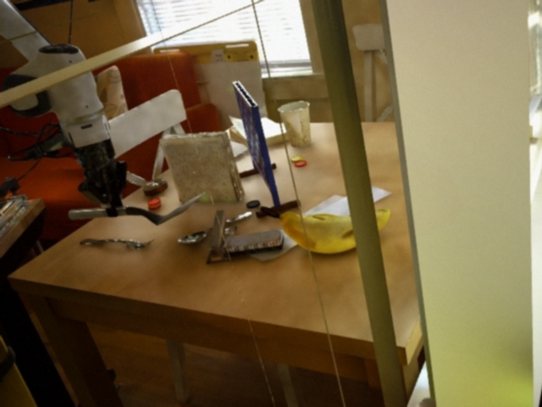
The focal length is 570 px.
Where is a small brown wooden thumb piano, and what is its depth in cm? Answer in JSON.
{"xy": [161, 187], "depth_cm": 147.4}
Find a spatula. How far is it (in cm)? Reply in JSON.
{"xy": [171, 214], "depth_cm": 115.1}
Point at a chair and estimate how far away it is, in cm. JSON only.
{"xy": [364, 40], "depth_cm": 218.2}
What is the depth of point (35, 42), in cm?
116.2
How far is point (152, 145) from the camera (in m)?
2.403
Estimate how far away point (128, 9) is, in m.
2.753
